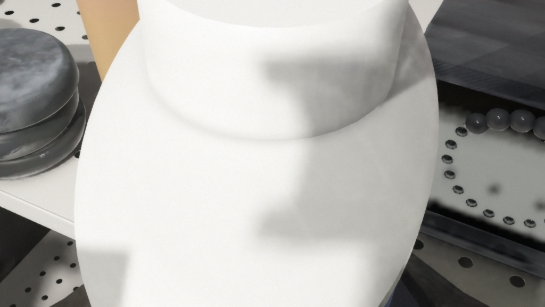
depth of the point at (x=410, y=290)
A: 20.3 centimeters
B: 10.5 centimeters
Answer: B
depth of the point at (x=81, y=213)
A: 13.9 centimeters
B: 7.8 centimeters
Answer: B
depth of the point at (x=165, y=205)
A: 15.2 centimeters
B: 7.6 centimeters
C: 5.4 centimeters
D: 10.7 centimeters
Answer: B
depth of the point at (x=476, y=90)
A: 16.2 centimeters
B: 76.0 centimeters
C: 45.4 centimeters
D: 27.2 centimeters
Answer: D
